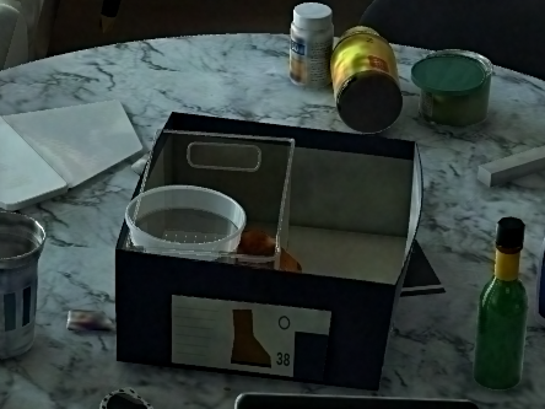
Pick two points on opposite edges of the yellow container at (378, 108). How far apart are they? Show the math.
Physical span ≈ 7.7 cm
Opposite edges: (333, 88), (398, 76)
Span in pixels = √((398 − 333)² + (88 − 76)²) = 66 px
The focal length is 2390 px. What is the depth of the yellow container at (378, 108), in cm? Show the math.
Depth = focal length × physical span ÷ span in pixels = 2390 × 7.7 ÷ 66 = 278.8 cm
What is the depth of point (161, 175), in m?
2.53
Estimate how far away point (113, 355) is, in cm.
237.3
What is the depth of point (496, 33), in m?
3.06
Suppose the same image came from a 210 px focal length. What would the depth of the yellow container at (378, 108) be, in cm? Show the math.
Depth = focal length × physical span ÷ span in pixels = 210 × 7.7 ÷ 66 = 24.5 cm
